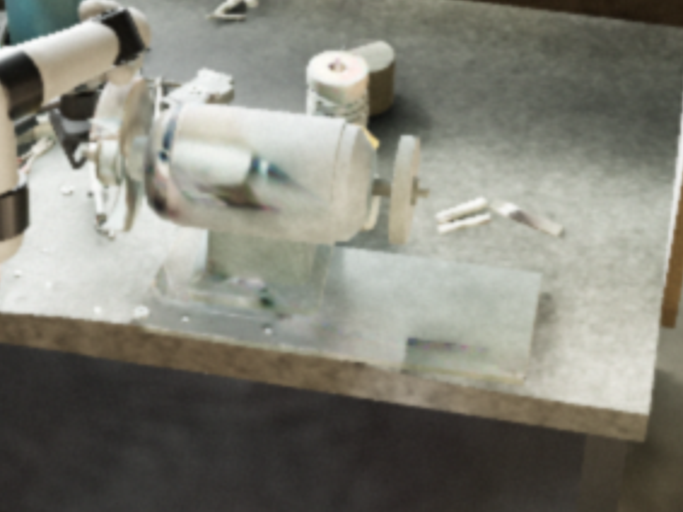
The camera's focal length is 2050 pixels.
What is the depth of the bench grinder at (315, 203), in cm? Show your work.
True size ≈ 33.3 cm
Edges: (295, 352), (328, 118)
Size in pixels = √((328 - 295)² + (352 - 118)²) = 236 px
Distance from the camera = focal length × true size / size in pixels = 2050 × 33.3 / 236 = 289.3 cm
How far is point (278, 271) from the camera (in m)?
2.895
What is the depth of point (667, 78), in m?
3.341
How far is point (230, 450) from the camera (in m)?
3.517
